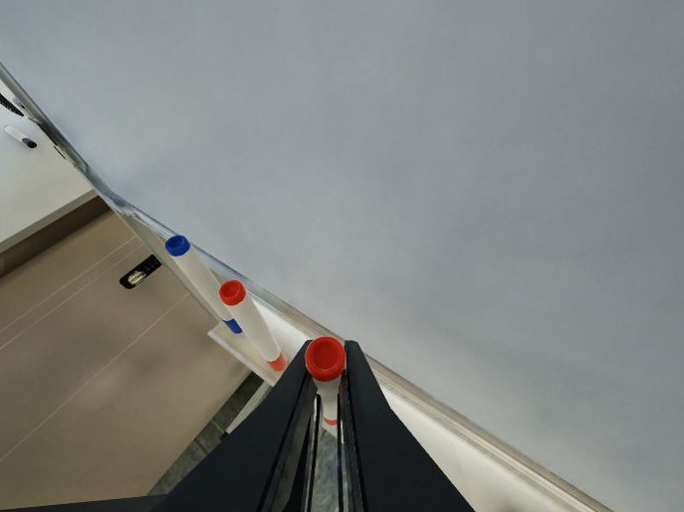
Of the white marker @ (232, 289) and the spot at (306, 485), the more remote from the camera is the white marker @ (232, 289).
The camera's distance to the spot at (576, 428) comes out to 10.3 centimetres.
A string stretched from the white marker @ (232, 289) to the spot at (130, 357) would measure 55.1 centimetres.
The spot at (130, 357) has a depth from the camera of 52.7 centimetres.
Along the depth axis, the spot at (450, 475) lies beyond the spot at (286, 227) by 3.9 centimetres.
